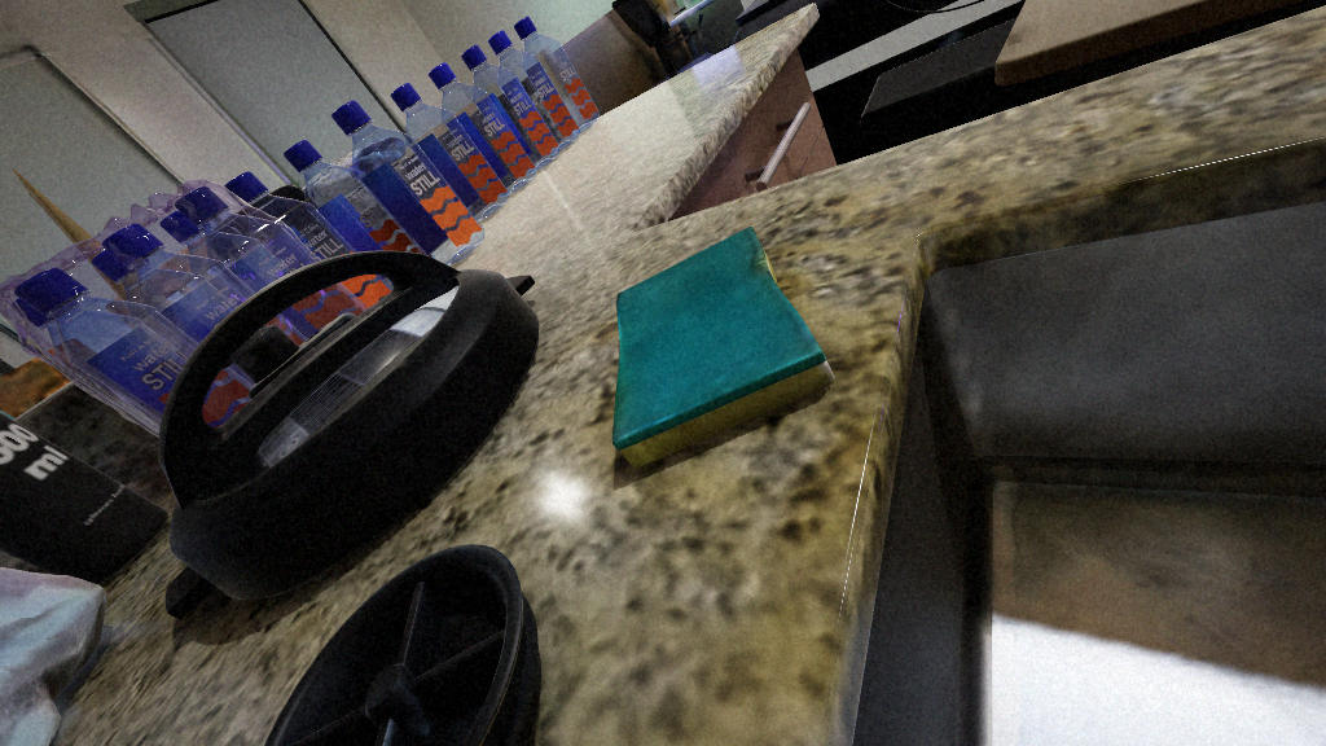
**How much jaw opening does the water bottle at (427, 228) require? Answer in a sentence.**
It's about 3.0 inches across.

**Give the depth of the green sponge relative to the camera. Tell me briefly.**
Depth: 6.8 inches.

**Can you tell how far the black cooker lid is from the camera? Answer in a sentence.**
The depth is 8.9 inches.

